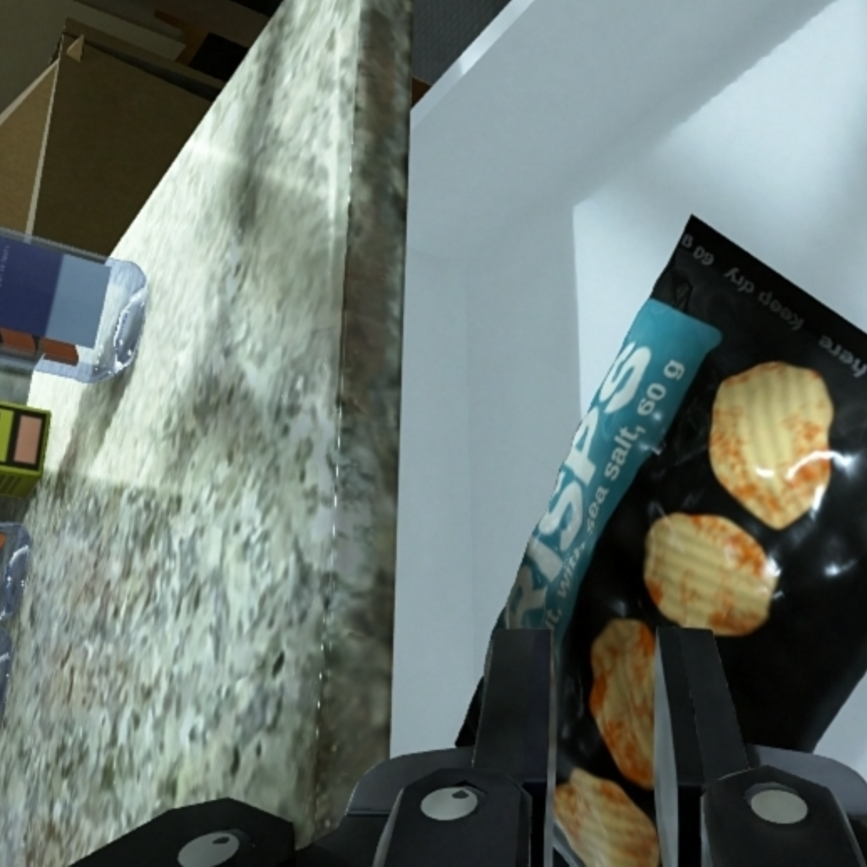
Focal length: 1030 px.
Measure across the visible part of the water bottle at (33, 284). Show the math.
Actual span: about 7.0 cm
Opposite edges: (16, 366), (44, 239)
Apparent span = sqrt((44 - 16)^2 + (366 - 239)^2) = 130 px
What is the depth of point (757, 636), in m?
0.295
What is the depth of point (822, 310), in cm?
33.3
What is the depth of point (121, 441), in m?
0.525
